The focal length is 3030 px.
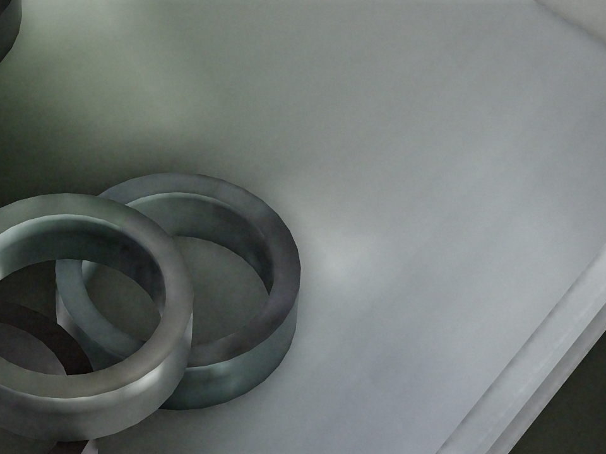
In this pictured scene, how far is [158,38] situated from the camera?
0.710 m

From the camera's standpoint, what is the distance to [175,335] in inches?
24.35

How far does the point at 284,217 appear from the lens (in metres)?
0.679

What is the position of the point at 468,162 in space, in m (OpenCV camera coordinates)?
(0.038, -0.015, 0.691)

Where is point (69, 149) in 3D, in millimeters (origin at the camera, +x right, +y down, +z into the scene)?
(-53, -18, 688)

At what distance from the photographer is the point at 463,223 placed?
0.681 metres

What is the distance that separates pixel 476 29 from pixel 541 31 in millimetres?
16

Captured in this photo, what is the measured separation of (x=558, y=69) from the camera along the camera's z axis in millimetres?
710

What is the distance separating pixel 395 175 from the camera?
2.257 feet

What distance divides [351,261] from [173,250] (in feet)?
0.182

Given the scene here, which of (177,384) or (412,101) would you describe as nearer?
(177,384)

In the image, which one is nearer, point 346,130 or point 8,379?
point 8,379

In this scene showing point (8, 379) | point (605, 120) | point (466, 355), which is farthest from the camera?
point (605, 120)

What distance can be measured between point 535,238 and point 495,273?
14 mm

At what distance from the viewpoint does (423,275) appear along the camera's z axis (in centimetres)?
67.1

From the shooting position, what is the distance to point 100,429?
2.030 feet

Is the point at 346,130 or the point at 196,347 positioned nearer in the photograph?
the point at 196,347

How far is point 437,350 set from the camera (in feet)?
2.161

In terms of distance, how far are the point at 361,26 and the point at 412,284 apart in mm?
76

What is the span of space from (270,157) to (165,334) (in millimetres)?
83

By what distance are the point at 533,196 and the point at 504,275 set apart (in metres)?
0.024

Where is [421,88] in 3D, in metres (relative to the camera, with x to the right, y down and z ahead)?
(0.028, -0.032, 0.704)

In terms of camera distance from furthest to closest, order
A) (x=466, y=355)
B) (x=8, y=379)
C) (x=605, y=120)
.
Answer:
(x=605, y=120), (x=466, y=355), (x=8, y=379)
